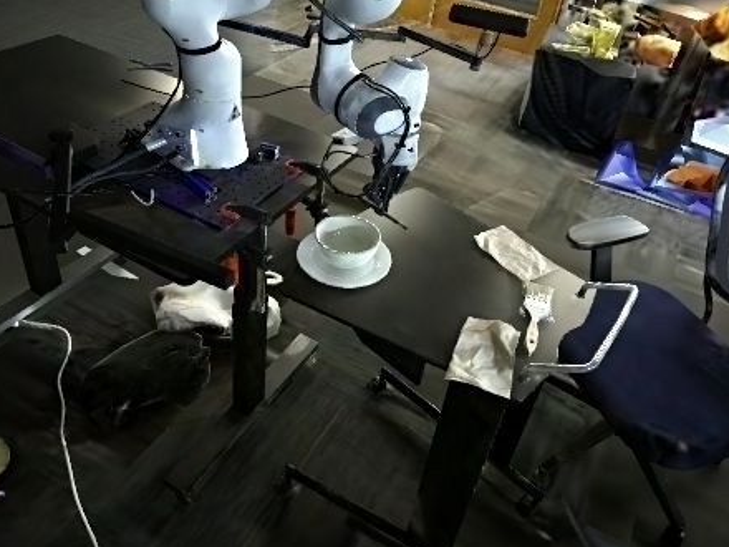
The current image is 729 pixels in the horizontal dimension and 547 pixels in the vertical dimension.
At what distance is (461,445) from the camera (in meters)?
1.235

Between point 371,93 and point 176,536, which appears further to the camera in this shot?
point 176,536

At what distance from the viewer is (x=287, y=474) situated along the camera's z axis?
1611 mm

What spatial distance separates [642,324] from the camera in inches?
63.38

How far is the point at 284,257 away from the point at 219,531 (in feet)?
3.519

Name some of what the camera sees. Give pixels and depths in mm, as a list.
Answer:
- dark bag (158, 352): 1844 mm
- white bowl (350, 241): 1304 mm
- crumpled off-white sheet (471, 362): 1100 mm

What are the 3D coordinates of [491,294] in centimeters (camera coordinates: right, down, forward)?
(25.0, 4.0, 125.3)

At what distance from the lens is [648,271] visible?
102.01 inches

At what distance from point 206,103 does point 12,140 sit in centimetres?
48.0

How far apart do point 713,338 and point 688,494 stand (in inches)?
19.42

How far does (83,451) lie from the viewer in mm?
1695

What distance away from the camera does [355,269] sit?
1260 millimetres

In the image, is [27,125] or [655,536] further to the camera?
[655,536]

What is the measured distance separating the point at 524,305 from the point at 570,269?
142.5 centimetres

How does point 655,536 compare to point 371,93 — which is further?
point 655,536

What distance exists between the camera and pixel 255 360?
64.42 inches

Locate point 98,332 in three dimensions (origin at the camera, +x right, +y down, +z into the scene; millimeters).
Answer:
(-841, 184, 2015)

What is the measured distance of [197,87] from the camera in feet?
3.819
